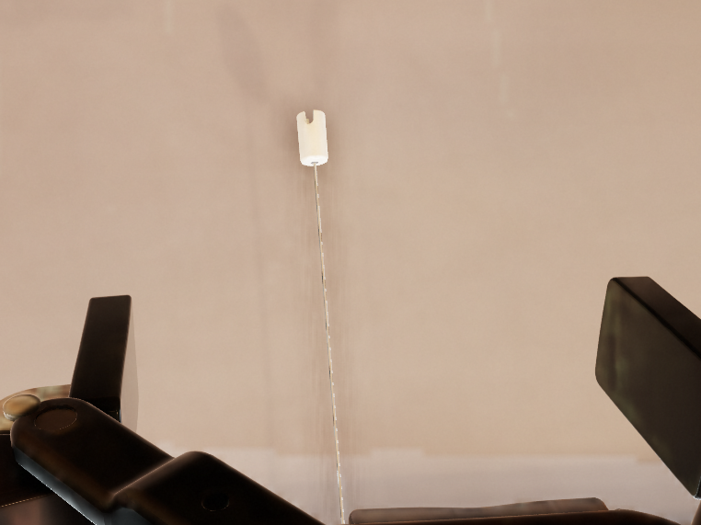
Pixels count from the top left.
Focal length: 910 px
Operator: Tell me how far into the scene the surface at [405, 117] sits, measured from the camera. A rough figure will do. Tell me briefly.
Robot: About 43 centimeters.
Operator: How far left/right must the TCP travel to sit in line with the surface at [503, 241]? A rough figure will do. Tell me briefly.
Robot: Approximately 11 centimeters right.
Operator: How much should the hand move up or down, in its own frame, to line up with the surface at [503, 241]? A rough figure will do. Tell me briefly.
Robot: The gripper should go 8 centimeters down.
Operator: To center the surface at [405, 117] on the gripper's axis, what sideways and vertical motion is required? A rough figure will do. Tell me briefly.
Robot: Shift 7 centimeters right and 3 centimeters down.
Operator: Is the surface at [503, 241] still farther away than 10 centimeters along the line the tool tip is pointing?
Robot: yep
